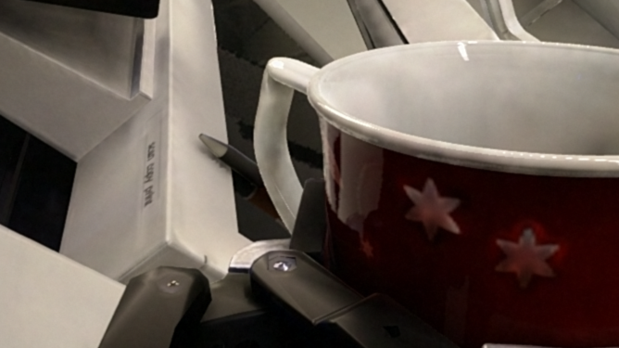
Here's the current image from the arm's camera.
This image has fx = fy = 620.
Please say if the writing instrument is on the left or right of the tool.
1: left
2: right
1
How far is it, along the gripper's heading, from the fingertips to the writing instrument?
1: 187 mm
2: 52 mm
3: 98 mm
1
